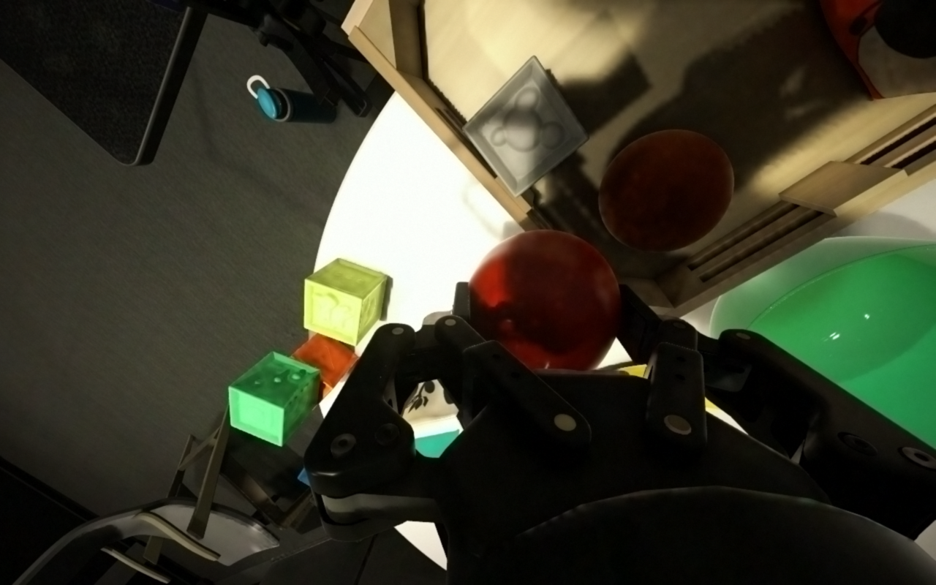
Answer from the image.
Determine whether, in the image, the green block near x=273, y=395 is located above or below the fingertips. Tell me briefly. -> The green block near x=273, y=395 appears below the fingertips in the image.
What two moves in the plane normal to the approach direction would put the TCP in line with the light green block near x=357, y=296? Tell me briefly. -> About 13.3 cm to the left and 4.9 cm down.
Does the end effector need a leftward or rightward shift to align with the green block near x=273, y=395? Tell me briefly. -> Easy: left.
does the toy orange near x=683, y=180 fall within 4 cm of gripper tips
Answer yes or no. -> No
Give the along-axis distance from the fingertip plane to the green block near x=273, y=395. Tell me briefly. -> The green block near x=273, y=395: 6.1 cm.
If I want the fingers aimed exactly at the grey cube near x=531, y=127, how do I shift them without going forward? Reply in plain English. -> 0.1 cm to the left and 7.9 cm up, then it's aligned.
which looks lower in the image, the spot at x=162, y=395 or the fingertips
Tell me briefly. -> In the image, the spot at x=162, y=395 appears lower than the fingertips.
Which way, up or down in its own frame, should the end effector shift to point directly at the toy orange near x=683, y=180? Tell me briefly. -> The gripper should go up.
